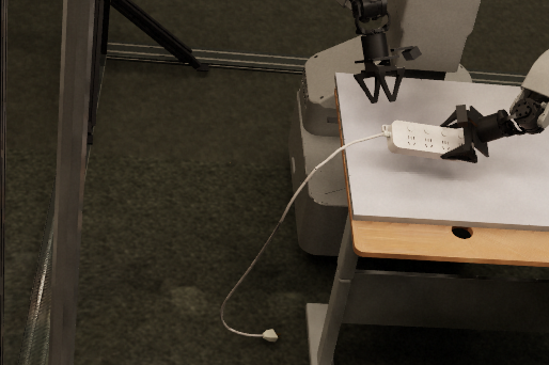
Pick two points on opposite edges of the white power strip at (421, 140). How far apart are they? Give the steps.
True span ≈ 7.6 cm
Opposite edges: (419, 156), (424, 123)
Apparent span = √((424 − 419)² + (156 − 123)²) = 33 px
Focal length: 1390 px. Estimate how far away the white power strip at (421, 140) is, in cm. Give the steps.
Depth = focal length × true span / apparent span = 1390 × 7.6 / 33 = 320.1 cm
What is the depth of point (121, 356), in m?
3.436
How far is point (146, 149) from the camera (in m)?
4.027
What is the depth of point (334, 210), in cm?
362.9
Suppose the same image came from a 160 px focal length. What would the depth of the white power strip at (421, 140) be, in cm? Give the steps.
Depth = focal length × true span / apparent span = 160 × 7.6 / 33 = 36.8 cm
